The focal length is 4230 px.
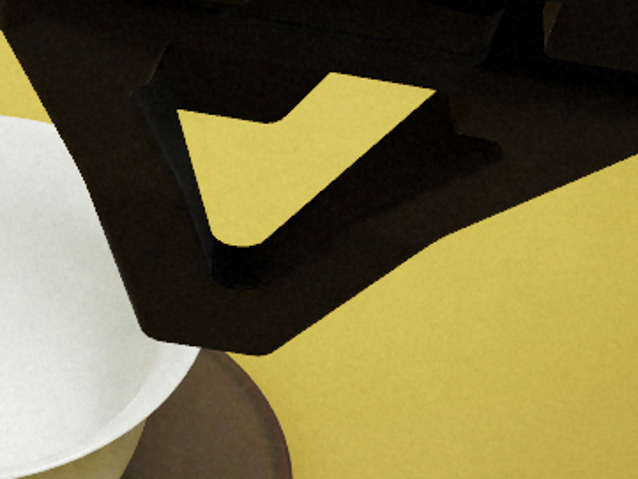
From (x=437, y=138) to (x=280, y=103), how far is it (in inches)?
2.28

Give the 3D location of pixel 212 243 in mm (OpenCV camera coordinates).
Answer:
(-11, 0, 444)

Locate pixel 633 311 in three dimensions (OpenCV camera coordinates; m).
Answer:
(0.059, 0.014, 0.791)

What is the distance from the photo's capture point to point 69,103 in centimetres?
40.4

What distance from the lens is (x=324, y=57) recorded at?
388mm

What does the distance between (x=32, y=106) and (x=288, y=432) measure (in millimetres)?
100

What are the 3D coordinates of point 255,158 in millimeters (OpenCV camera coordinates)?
(-12, -16, 819)

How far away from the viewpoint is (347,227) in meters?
0.430

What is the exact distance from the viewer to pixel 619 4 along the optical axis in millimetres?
364

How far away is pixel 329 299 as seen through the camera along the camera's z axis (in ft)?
1.454

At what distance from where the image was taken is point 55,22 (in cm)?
38.5

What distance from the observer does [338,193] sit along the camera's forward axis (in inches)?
17.08

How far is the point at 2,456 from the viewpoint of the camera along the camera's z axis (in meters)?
0.748

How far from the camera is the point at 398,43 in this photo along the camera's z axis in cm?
38.7
